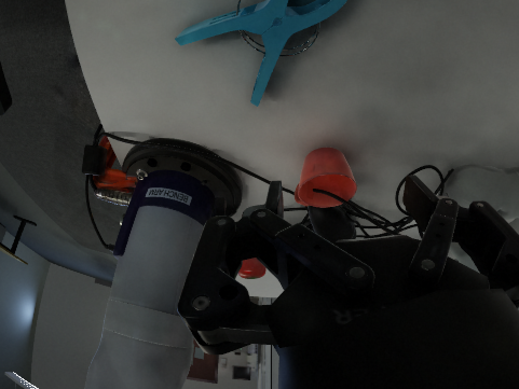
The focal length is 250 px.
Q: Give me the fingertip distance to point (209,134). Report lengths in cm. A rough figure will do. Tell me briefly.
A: Right now, point (209,134) is 14 cm from the gripper tips.
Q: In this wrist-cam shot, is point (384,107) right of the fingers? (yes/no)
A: yes
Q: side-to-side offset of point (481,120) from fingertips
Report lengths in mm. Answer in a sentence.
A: Laterally, point (481,120) lies away from the gripper tips by 168 mm to the right.
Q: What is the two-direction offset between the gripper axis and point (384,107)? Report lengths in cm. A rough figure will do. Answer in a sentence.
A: The gripper should go 5 cm to the right and 5 cm up.
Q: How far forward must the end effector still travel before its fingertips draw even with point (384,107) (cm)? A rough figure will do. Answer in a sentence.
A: Projected onto the approach axis, the distance from the fingertips to point (384,107) comes to 6 cm.
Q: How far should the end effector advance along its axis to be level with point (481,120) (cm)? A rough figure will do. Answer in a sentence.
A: Along the gripper's pointing direction, point (481,120) lies ahead of the fingertips by 7 cm.
